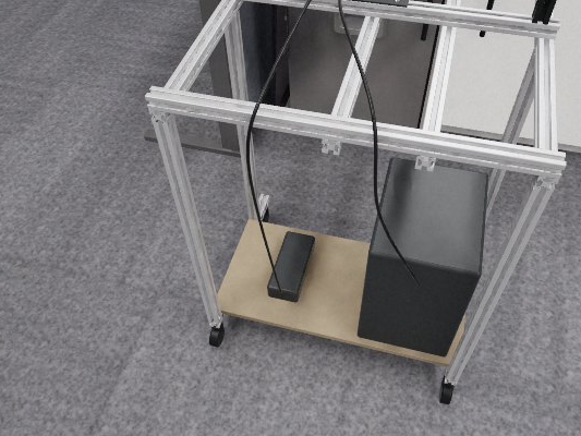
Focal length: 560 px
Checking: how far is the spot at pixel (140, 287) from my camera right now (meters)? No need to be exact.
1.20 m.

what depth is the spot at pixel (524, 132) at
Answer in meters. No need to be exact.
1.40 m.

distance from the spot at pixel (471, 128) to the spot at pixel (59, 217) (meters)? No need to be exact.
1.04 m.

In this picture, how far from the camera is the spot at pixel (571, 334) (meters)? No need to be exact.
1.10 m.

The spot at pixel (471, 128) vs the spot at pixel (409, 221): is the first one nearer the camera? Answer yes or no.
No.

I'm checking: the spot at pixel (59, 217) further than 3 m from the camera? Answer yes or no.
No.

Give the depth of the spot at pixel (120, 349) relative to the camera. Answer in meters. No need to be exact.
1.11 m.

